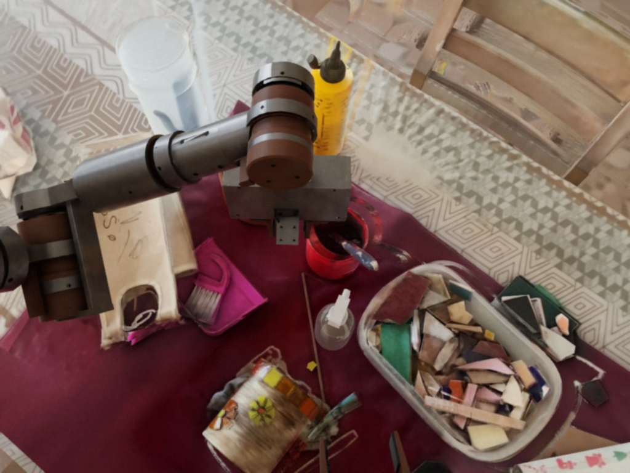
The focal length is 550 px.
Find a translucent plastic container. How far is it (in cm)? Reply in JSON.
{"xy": [165, 98], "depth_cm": 76.4}
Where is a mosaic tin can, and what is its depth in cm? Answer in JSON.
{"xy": [280, 416], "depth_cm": 72.5}
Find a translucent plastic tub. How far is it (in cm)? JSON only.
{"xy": [495, 319], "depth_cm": 83.6}
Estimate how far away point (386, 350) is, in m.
0.826
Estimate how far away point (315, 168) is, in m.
0.624
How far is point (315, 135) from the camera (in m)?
0.479
